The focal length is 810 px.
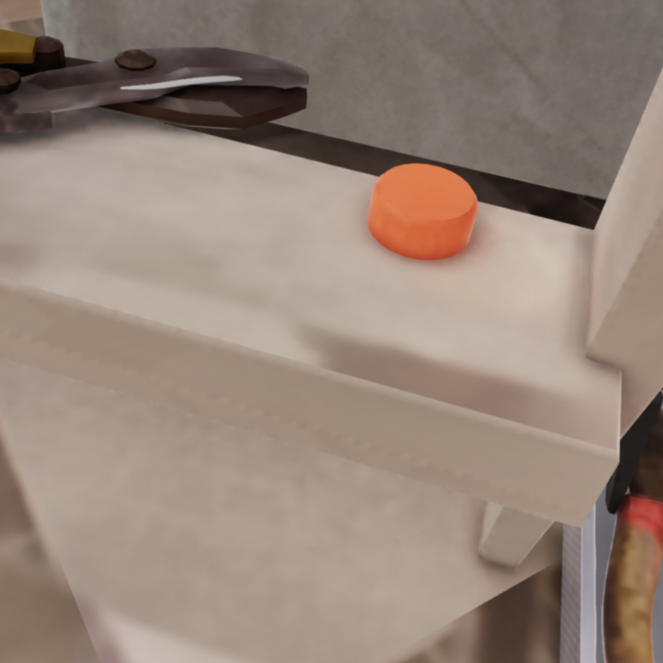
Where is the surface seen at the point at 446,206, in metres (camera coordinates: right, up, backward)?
(0.030, 0.032, -0.210)

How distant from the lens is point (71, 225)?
208 millimetres

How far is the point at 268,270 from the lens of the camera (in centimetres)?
20.3

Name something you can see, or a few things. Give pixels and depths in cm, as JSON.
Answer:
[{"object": "orange cap", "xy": [430, 218], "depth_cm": 20.5}, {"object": "tin snips", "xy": [134, 85], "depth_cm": 23.4}]

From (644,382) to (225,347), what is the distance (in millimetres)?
100

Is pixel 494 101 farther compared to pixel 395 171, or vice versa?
pixel 494 101

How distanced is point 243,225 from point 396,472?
0.076 m

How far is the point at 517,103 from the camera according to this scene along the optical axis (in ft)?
1.653

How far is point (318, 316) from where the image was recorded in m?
0.193

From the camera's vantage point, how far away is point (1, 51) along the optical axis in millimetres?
229

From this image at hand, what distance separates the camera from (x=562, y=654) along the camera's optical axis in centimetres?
36.7

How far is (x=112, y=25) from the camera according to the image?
53.9 cm

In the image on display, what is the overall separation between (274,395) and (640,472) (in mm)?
286

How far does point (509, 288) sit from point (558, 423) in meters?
0.044

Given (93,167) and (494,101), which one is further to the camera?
(494,101)

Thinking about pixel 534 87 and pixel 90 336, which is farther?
pixel 534 87

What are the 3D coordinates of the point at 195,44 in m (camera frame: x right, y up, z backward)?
(-0.089, 0.188, -0.533)

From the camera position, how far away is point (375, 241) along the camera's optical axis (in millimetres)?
216
